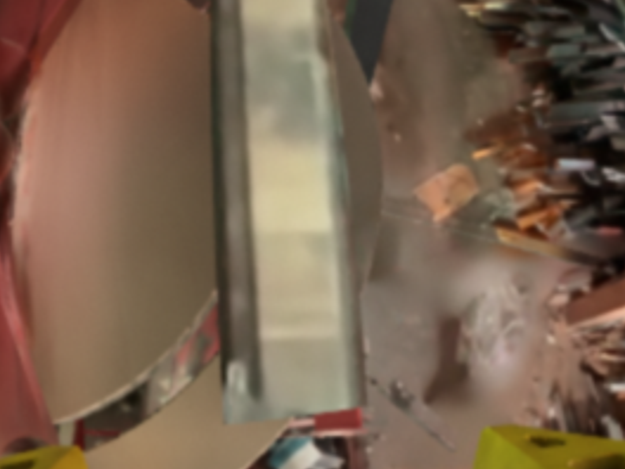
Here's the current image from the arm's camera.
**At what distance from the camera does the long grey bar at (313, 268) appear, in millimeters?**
136 mm.

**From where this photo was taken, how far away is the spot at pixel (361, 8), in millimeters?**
594 mm.

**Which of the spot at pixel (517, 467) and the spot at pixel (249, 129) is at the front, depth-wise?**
The spot at pixel (517, 467).

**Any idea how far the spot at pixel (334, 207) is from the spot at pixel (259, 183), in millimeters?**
20 mm.

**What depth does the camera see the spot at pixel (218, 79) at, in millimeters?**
148 mm.

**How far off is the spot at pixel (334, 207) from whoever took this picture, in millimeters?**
140 mm.

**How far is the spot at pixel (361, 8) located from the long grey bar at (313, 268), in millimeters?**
533 mm.

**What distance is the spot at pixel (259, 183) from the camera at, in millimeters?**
141 mm.

